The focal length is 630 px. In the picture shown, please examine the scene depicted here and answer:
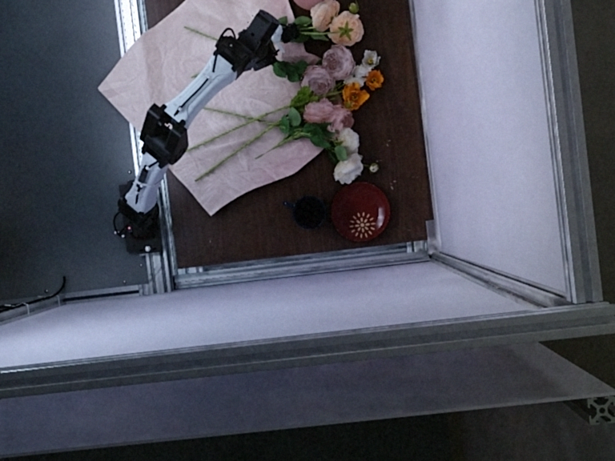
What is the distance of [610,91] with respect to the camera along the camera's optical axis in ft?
7.915

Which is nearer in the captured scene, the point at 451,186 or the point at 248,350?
the point at 248,350

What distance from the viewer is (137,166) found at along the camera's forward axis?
1.726m

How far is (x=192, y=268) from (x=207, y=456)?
51.9 cm

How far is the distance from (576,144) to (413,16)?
110.9cm

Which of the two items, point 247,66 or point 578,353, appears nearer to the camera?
point 247,66

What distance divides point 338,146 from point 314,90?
160mm

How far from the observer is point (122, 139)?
172.3 centimetres

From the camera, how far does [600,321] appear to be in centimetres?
67.6

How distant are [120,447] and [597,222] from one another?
1.876m

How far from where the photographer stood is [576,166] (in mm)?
704

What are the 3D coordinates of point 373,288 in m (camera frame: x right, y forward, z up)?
(0.136, 1.297, -0.119)

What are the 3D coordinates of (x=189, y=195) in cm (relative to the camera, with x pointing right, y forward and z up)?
(-32.2, 172.2, 9.5)

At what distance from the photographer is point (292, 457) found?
172.7 cm

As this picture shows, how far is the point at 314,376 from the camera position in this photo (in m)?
0.921

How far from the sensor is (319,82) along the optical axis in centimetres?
165.1

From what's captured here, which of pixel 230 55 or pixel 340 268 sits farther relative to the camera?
pixel 340 268
